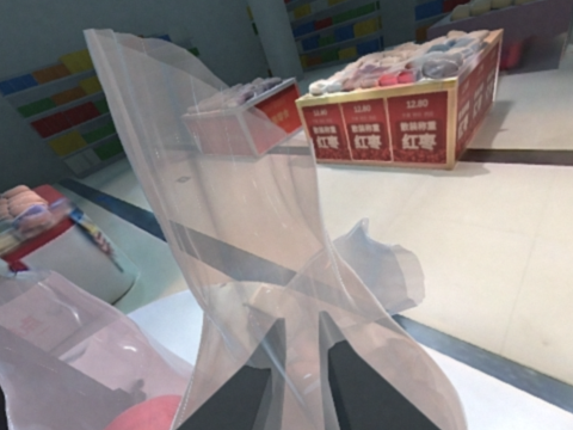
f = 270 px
sensor-to-point (492, 277) distance (mm): 1254
point (518, 303) range from camera (mm): 1102
point (560, 338) observed depth (mm): 932
viewer distance to point (442, 264) (mm): 1432
point (496, 360) depth estimate (mm): 960
